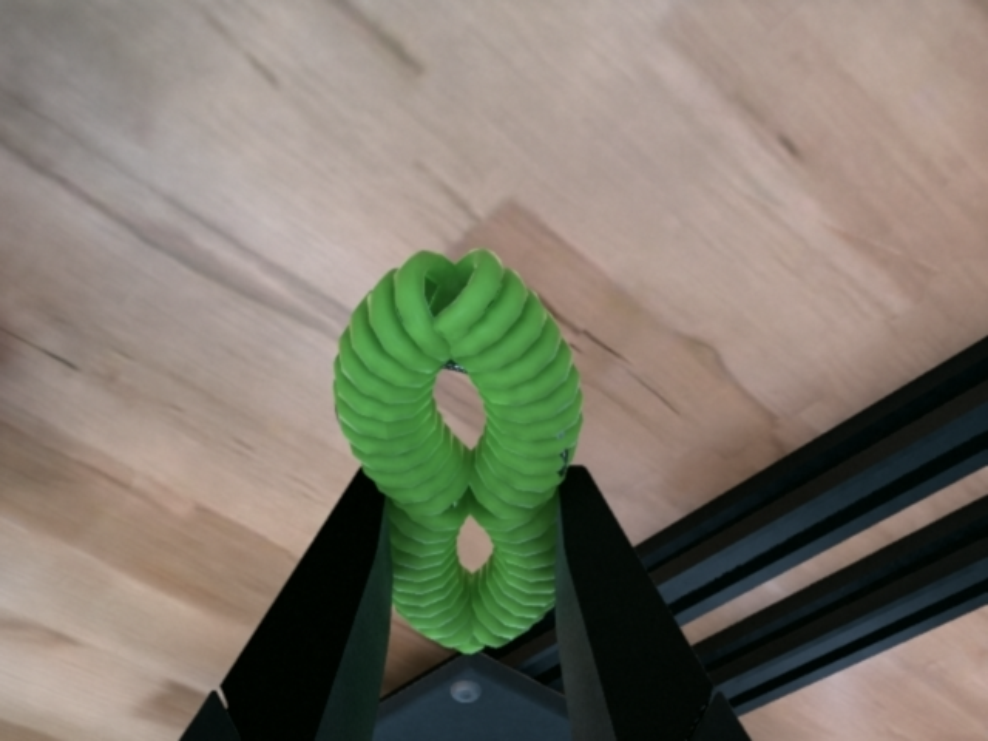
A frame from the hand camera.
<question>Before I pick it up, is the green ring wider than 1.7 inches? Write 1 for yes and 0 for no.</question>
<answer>0</answer>
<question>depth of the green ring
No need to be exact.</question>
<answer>Looks like 4 inches.</answer>
